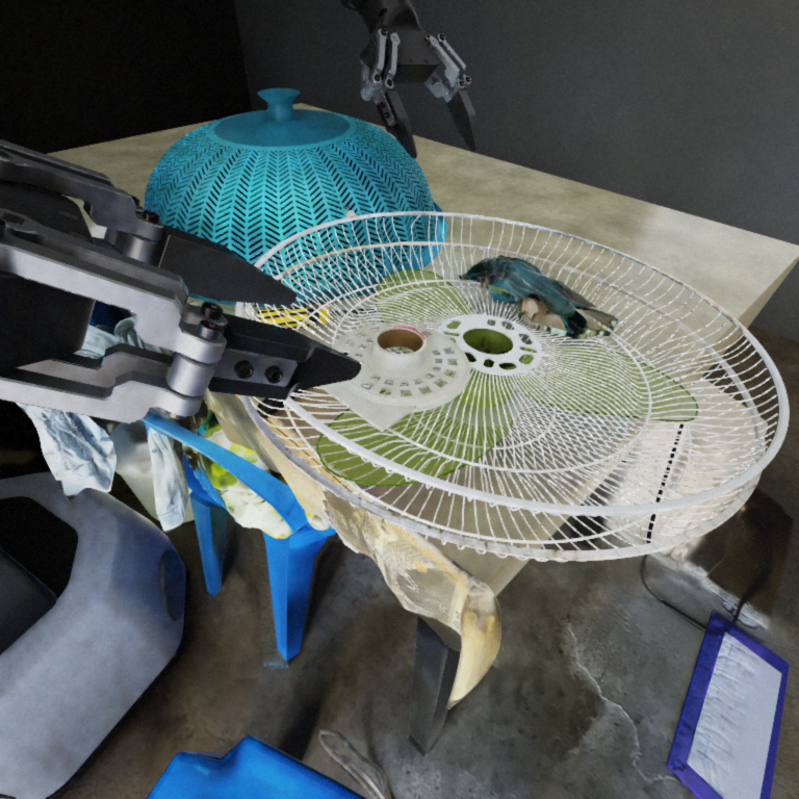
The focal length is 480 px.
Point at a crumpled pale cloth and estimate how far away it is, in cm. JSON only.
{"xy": [76, 446], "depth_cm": 58.6}
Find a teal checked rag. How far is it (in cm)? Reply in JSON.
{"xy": [517, 280], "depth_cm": 48.2}
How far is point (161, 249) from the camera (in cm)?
18.0
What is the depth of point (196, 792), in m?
0.510
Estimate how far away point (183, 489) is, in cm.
60.4
